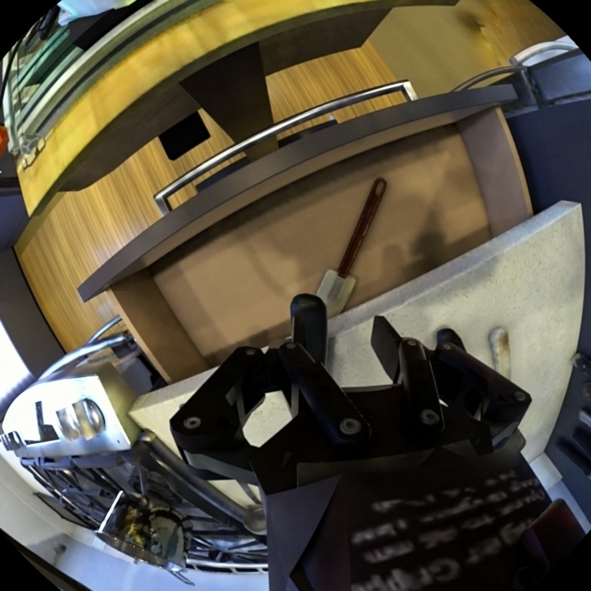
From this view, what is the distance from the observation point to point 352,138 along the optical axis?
218mm

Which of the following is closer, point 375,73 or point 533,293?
point 533,293

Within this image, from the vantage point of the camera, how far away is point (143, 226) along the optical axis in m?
1.054

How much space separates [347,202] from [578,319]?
0.438 metres

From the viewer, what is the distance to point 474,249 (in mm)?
241

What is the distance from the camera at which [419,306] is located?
22.3cm

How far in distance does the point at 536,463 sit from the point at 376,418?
761mm

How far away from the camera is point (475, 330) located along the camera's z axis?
0.766ft

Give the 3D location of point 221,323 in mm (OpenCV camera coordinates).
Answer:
(-128, 49, 434)

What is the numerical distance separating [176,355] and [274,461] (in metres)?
0.371

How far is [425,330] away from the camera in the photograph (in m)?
0.232

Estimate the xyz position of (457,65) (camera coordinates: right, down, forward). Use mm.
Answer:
(835, -1182, 768)

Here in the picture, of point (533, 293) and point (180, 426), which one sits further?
point (533, 293)

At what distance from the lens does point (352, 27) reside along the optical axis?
0.712 feet

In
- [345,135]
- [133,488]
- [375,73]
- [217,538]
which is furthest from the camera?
[375,73]

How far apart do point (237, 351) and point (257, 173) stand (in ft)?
0.604

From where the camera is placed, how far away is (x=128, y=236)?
1.065 metres
